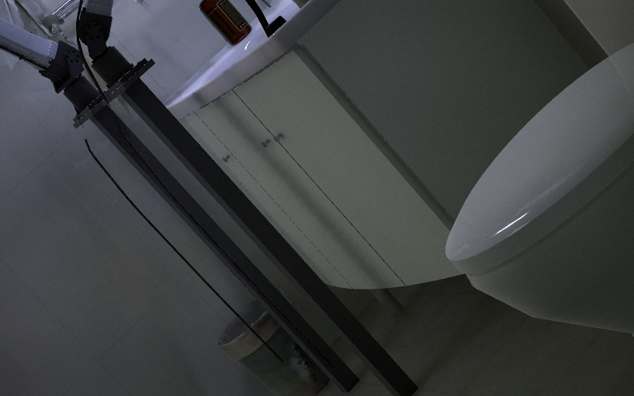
Between the brown glass refill bottle at (x=217, y=12) and the cabinet door at (x=369, y=202), the lens is nearest to the cabinet door.
Taking depth into account, the brown glass refill bottle at (x=217, y=12) and the cabinet door at (x=369, y=202) are 0.79 m apart.
Measured in 3D, the distance from point (x=207, y=389) to point (x=283, y=384) is 0.24 m.
The depth of point (x=82, y=190) is 3.13 m.
From the lens, point (x=283, y=384) is about 3.07 m away.
In this image, the depth of point (x=247, y=368) is roughly 3.09 m.
